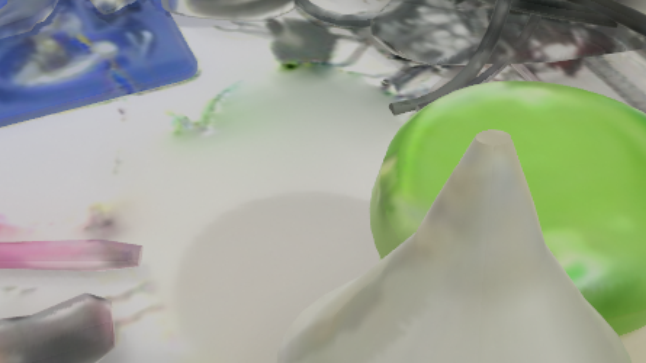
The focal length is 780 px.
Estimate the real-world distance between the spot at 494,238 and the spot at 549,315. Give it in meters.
0.016 m

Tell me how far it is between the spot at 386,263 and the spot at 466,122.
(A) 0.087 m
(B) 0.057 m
(A)

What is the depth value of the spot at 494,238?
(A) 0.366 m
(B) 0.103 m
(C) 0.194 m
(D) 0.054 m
(B)

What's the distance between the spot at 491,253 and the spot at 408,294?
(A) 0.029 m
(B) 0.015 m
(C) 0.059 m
(B)

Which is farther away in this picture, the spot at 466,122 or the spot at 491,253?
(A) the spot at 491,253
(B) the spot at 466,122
(B)

